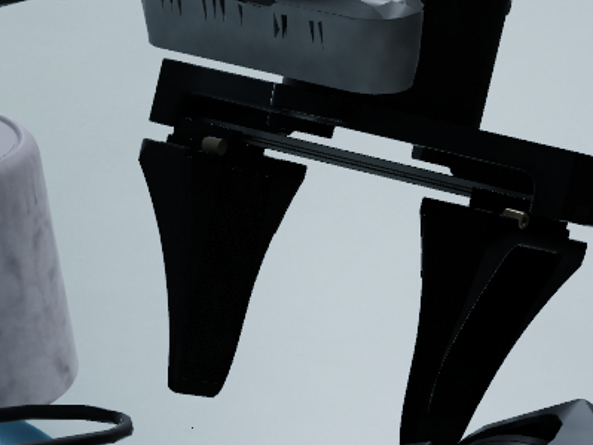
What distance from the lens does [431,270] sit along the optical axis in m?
1.08

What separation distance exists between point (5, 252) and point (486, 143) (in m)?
0.25

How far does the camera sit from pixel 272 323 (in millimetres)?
1473

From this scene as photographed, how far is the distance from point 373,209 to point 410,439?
0.48 metres

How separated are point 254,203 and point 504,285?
88 millimetres

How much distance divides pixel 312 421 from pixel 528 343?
0.10m

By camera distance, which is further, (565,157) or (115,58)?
(115,58)

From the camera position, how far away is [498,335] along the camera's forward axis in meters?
1.10

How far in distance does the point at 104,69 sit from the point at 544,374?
320 millimetres

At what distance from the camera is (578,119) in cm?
163.1

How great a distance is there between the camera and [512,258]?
1099mm

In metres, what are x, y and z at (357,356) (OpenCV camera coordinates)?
(0.022, 0.049, 1.450)

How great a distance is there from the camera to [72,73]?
1676 millimetres

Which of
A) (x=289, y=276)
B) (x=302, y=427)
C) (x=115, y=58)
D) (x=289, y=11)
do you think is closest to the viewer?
(x=289, y=11)

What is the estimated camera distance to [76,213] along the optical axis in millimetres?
1557

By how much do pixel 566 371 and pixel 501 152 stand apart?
1.220ft

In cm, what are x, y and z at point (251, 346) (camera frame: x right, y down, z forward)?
(-1.6, 4.5, 145.7)

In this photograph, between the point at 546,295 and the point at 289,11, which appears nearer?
the point at 289,11

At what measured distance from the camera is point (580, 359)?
144.7cm

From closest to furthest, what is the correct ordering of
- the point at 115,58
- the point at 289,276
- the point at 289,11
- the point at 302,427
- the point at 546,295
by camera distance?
the point at 289,11
the point at 546,295
the point at 302,427
the point at 289,276
the point at 115,58

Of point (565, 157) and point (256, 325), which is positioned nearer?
point (565, 157)

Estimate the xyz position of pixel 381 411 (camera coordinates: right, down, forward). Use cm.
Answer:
(3.0, 6.7, 141.3)

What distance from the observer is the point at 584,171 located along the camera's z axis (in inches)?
42.23
